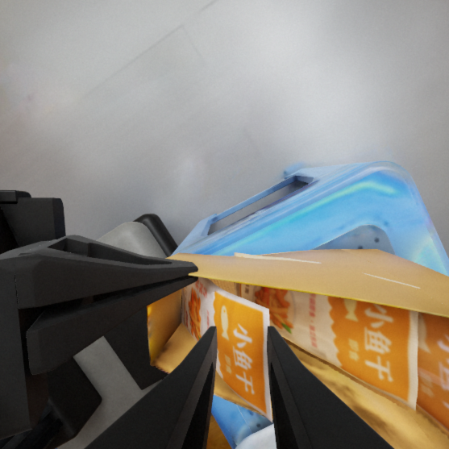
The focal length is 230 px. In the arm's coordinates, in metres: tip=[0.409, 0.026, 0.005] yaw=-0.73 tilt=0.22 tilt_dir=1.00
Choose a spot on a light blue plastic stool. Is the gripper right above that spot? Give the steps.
Light blue plastic stool: pixel (340, 196)
Where the gripper would land: (243, 323)
Gap right in the picture ≈ 0.082 m
Gap up in the picture ≈ 0.071 m
Picture right, in the arm's axes = (cos(yaw), sin(yaw)) = (cos(-0.73), sin(-0.73)) = (0.745, -0.667)
Picture up, in the arm's axes = (-sin(yaw), cos(yaw)) = (0.667, 0.745)
Move = gap right × picture right + gap up × picture up = 0.082 × (0.745, -0.667) + 0.071 × (0.667, 0.745) = (0.108, -0.002) m
Goal = tip + move = (0.409, 0.026) + (0.108, -0.002) = (0.517, 0.024) m
Length of the move = √(0.108² + (-0.002)²) = 0.108 m
Lined up (within 0.02 m)? 0.108 ≥ 0.02, so no
